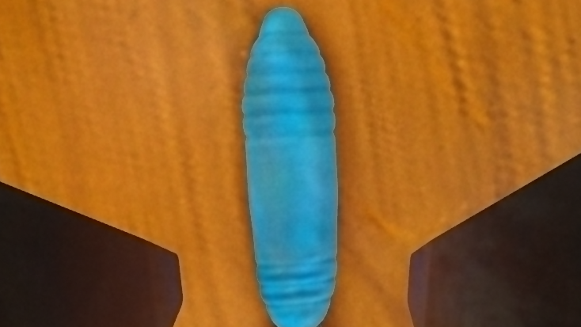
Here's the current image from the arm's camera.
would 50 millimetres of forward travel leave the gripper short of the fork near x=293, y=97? No.
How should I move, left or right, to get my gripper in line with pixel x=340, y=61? Right.
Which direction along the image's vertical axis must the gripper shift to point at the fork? Up.
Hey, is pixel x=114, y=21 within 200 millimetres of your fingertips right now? Yes.
